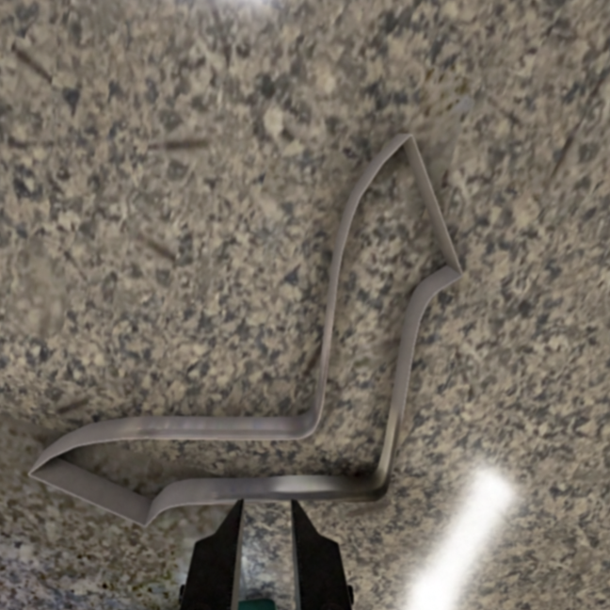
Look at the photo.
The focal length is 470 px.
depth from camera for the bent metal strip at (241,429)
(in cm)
24.9
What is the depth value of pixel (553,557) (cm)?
31.4
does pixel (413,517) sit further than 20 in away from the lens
no
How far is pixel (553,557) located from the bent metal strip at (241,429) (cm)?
22.1
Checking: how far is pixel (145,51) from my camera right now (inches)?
7.7
